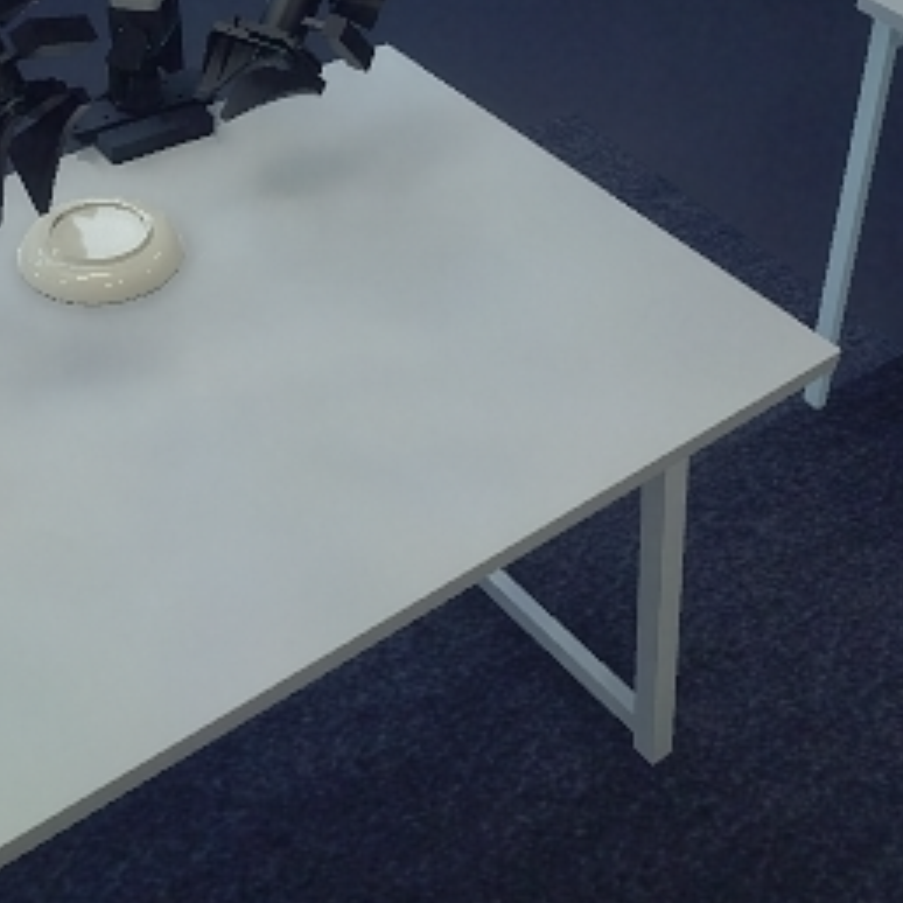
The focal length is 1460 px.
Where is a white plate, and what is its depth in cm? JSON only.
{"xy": [106, 246], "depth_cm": 158.9}
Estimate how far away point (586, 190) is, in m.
1.767
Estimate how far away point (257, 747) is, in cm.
205.0
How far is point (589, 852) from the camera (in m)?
1.956
